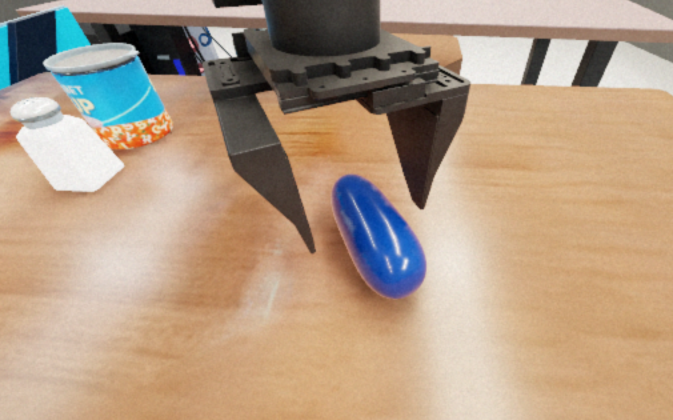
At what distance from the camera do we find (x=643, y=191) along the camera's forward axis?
0.213 metres

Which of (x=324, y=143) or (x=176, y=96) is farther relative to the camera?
(x=176, y=96)

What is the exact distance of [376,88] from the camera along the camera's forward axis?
0.133m

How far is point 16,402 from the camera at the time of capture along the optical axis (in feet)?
0.614

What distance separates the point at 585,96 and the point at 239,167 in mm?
429

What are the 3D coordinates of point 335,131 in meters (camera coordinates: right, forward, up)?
(0.004, 0.330, 0.089)

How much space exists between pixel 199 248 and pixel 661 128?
46.2 cm

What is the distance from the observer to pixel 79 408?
0.179 meters

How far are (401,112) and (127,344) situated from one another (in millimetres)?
204

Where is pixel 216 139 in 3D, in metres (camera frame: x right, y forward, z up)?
(-0.121, 0.343, 0.079)

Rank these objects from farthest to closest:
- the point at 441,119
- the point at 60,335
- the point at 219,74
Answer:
the point at 60,335
the point at 219,74
the point at 441,119

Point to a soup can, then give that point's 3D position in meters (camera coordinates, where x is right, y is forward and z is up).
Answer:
(64, 59), at (-0.246, 0.319, 0.145)

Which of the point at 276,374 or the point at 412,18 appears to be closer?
the point at 276,374

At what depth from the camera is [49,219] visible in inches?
11.12

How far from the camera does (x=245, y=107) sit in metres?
0.156

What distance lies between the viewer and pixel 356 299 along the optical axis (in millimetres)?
192

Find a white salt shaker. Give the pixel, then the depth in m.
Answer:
(59,154), 0.276 m

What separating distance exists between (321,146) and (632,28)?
0.722 m

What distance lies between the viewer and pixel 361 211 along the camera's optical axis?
0.613 feet
